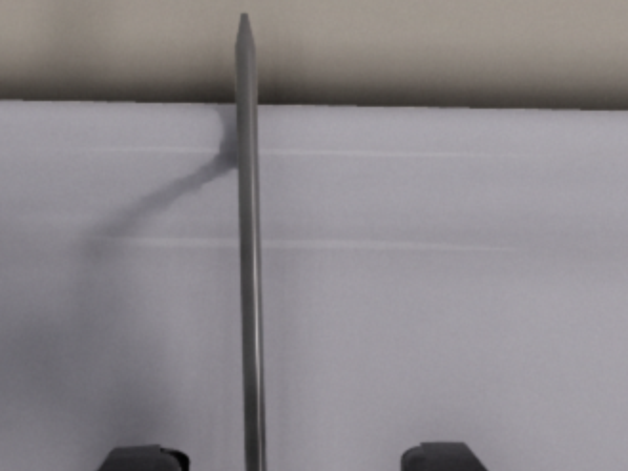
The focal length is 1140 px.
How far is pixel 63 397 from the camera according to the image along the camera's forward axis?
0.15 meters

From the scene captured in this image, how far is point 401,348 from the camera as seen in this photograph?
0.15m

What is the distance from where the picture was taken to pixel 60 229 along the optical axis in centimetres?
15.0

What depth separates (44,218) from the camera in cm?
14.9

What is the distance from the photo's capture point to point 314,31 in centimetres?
15.5

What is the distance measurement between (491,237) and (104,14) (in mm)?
61

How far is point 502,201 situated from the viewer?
0.14 meters

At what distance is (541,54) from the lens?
0.511 feet

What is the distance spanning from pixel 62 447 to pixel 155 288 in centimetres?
2.4

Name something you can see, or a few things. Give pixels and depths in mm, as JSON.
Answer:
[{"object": "metal skewer", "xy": [249, 260], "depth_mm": 134}]

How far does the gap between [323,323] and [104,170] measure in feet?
0.12

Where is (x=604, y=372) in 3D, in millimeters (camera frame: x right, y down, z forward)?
(38, 18, 152)

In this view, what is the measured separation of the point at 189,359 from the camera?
152 millimetres

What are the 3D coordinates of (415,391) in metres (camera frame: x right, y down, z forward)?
(0.013, 0.021, 0.152)
